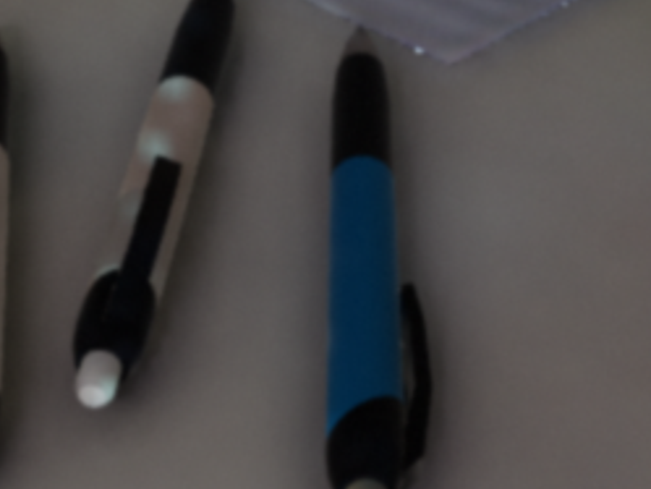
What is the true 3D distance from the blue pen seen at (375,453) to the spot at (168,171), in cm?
7.8
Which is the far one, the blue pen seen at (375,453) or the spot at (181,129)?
spot at (181,129)
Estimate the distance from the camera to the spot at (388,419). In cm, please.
23.6
